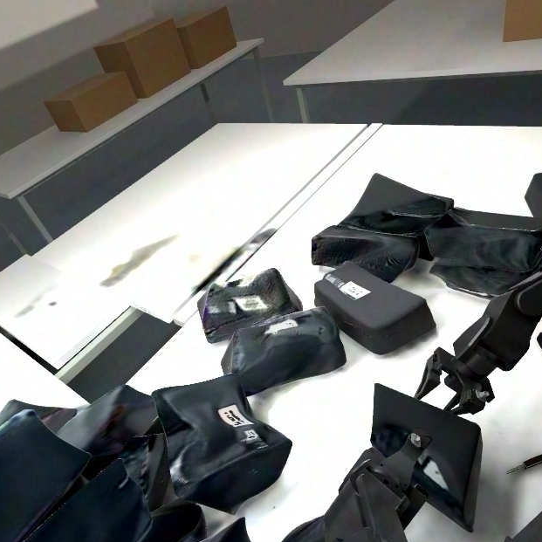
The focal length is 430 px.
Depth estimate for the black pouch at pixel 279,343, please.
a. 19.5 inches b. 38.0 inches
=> b
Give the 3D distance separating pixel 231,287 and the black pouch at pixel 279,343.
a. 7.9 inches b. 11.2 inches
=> b
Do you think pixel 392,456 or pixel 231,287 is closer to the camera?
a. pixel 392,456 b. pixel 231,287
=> a
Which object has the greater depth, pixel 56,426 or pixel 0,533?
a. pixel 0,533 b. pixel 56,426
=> b
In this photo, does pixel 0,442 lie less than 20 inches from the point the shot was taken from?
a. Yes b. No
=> b
